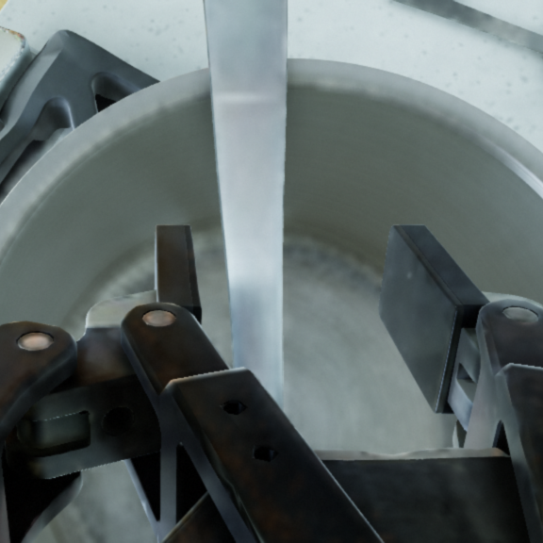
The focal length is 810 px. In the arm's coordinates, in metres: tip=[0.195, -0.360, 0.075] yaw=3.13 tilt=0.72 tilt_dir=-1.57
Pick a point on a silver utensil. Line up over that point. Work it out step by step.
Silver utensil: pixel (255, 101)
Spot straight below the gripper: (271, 286)
Offset right in the picture ≈ -0.002 m
Offset up in the picture ≈ 0.048 m
Picture right, in the arm's axes = (cos(yaw), sin(yaw)) = (cos(3.13), sin(3.13)) = (-1.000, 0.012)
Picture up, in the arm's axes = (-sin(yaw), cos(yaw)) = (-0.012, -1.000)
Move = offset right × picture right + offset up × picture up = -0.002 × (-1.000, 0.012) + 0.048 × (-0.012, -1.000) = (0.001, -0.048) m
New position = tip + move = (0.195, -0.360) + (0.001, -0.048) = (0.196, -0.408) m
Distance to move = √(0.001² + (-0.048)²) = 0.048 m
Already lined up (within 0.02 m)? 0.048 ≥ 0.02, so no
